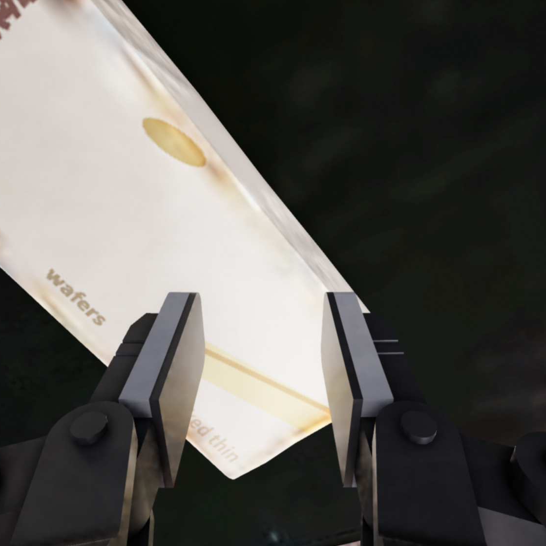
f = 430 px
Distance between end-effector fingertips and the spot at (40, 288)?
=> 98 mm
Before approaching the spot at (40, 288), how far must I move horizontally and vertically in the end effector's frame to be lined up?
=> left: 82 mm, then down: 16 mm
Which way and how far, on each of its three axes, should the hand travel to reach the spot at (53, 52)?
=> left: 62 mm, then up: 60 mm, then forward: 58 mm
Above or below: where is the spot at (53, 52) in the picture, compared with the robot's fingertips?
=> above
